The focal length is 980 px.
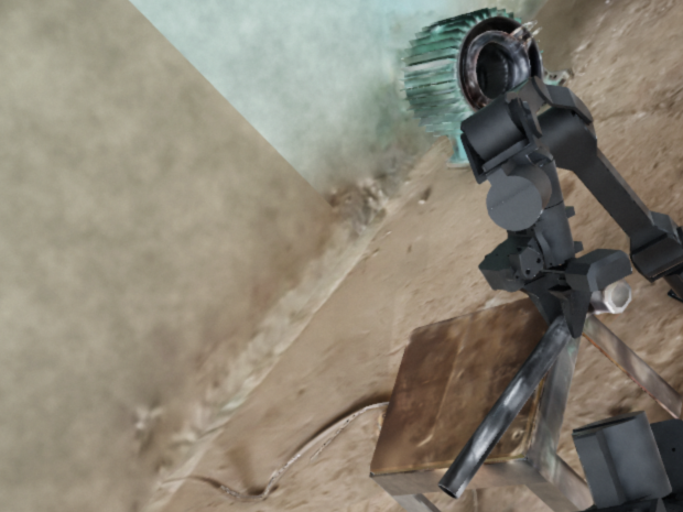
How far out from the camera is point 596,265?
1005mm

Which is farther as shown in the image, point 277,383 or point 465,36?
point 277,383

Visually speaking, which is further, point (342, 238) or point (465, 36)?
point (342, 238)

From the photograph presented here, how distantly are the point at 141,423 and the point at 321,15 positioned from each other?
1.042 meters

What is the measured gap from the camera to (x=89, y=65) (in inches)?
82.79

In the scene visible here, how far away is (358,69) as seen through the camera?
239.6 centimetres

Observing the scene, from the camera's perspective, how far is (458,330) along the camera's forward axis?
1330 mm

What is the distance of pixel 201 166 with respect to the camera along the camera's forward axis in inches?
88.01

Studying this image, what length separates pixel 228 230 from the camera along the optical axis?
227.9cm

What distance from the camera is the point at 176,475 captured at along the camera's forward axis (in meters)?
2.235

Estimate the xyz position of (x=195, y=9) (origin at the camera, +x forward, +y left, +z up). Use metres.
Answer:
(2.197, 0.328, 0.554)

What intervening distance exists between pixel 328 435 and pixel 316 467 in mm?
75

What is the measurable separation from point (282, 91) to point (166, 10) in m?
0.326

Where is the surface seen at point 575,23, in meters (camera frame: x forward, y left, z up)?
(2.412, -0.576, 0.572)

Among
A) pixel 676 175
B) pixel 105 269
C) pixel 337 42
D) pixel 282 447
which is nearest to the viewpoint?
pixel 676 175

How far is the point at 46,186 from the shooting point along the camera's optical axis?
2084mm

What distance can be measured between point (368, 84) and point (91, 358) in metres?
0.930

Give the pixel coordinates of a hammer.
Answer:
(512,396)
